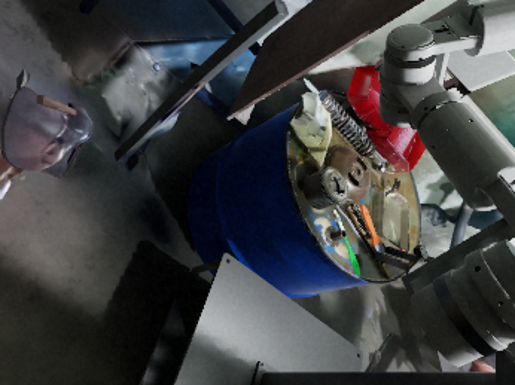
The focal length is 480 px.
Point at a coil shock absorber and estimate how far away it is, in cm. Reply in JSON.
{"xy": [357, 141], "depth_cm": 139.6}
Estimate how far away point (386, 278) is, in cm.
131.0
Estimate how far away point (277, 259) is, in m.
1.316
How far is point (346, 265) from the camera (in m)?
1.233
